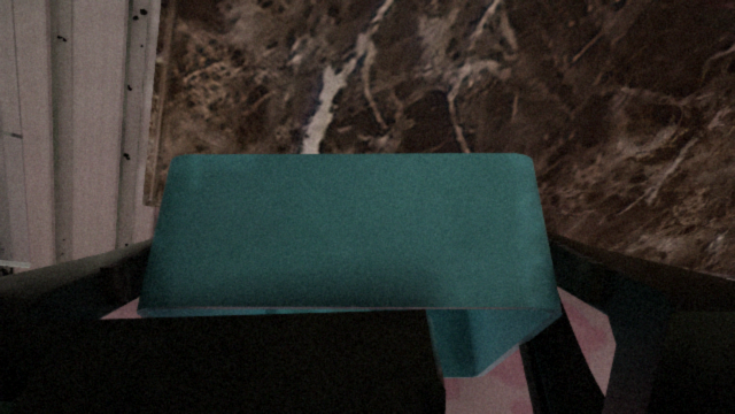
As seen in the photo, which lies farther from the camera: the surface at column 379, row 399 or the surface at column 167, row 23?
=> The surface at column 167, row 23 is further.
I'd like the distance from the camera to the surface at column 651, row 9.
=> That's 0.308 meters.
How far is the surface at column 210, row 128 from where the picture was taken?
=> About 0.324 meters.
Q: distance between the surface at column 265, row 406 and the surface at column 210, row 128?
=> Approximately 0.266 meters.
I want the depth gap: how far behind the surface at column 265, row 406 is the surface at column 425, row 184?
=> 0.052 meters.
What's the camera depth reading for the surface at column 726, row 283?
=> Roughly 0.100 meters from the viewpoint.
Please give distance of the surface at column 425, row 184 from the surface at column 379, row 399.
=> roughly 0.058 meters
